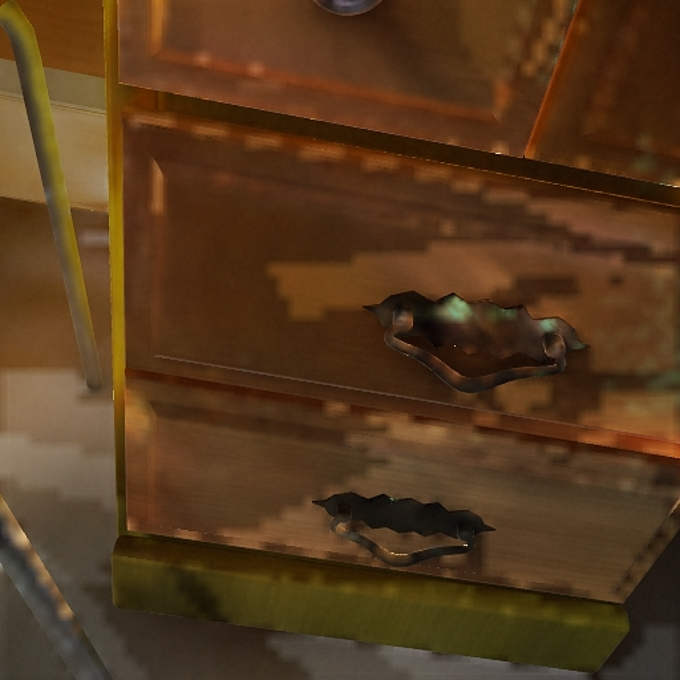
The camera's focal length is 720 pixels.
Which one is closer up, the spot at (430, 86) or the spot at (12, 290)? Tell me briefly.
That would be the spot at (430, 86).
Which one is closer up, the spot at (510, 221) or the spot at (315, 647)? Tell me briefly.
That would be the spot at (510, 221).
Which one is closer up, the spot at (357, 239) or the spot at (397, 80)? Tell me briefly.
That would be the spot at (397, 80).
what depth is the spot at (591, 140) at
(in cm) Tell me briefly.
About 29.8 cm.
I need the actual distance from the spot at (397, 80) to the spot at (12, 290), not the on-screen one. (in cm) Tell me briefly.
It comes to 64.9 cm.
